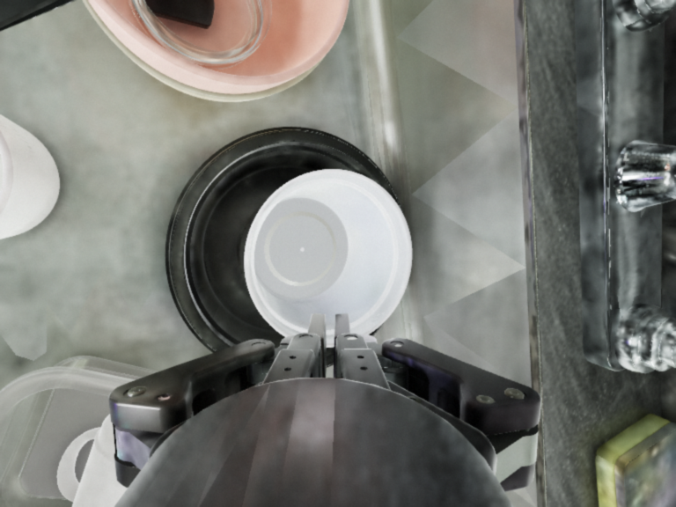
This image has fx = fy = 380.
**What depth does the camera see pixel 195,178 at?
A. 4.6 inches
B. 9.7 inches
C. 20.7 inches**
B

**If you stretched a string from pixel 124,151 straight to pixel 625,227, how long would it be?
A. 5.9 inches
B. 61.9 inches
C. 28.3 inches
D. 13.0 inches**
D

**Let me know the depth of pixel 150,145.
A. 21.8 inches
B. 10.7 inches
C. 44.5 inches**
B

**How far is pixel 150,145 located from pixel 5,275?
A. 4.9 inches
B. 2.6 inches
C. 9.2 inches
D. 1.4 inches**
A

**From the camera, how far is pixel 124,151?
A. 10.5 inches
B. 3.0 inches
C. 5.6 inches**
A

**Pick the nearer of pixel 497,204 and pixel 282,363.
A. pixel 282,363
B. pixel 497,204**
A

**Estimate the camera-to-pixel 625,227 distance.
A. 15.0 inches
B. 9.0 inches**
B

